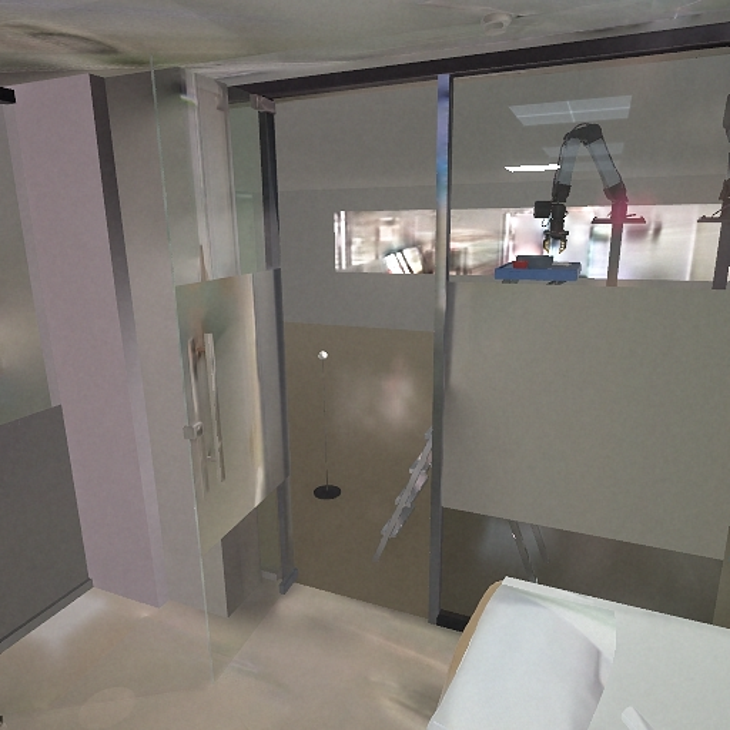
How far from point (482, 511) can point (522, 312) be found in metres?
0.903

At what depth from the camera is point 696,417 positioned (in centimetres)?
202.0

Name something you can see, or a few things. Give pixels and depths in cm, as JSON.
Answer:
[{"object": "glass door", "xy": [203, 154], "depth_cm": 199.1}]

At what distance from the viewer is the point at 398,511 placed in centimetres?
300.9

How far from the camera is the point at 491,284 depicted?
7.209ft

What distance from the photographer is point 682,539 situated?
2142 millimetres

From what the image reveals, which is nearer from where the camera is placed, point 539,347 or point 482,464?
point 539,347

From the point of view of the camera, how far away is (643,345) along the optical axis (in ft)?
6.670

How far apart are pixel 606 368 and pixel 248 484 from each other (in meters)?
1.578

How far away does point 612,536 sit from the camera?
2.246 m

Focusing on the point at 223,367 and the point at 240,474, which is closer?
the point at 223,367

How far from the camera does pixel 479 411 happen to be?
2.342 metres

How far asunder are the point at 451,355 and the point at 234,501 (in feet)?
3.665

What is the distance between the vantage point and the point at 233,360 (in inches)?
89.51

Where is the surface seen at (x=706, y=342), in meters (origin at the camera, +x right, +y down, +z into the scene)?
(1.211, -0.078, 1.952)

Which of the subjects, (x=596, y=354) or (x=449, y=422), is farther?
(x=449, y=422)

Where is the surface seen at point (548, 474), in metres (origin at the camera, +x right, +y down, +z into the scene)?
(0.762, 0.454, 2.290)

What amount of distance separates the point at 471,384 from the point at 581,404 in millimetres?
439
